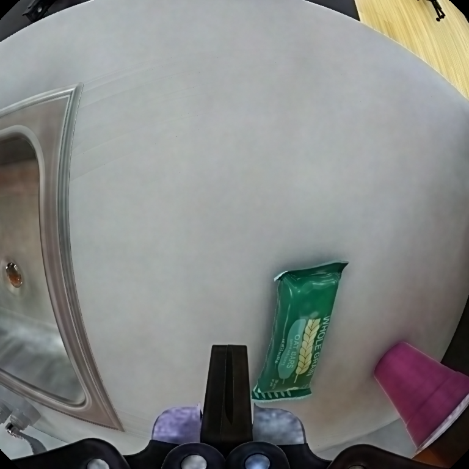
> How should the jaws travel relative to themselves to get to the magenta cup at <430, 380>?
right: 18.5 cm / down: 9.6 cm / forward: 2.5 cm
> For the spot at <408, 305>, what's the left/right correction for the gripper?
right: 19.0 cm
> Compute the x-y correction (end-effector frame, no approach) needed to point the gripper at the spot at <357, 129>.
right: 9.7 cm / up: 11.4 cm
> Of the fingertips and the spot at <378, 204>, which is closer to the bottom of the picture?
the fingertips
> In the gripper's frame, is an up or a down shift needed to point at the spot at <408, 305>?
down
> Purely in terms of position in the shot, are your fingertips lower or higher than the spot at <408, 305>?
lower
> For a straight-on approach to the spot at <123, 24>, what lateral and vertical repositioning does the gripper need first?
left: 8.8 cm / up: 20.8 cm
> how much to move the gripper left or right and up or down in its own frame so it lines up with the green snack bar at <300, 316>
right: 4.5 cm / down: 1.7 cm
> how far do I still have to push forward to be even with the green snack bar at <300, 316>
5.9 cm
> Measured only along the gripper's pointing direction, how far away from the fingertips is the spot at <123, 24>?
6.9 cm
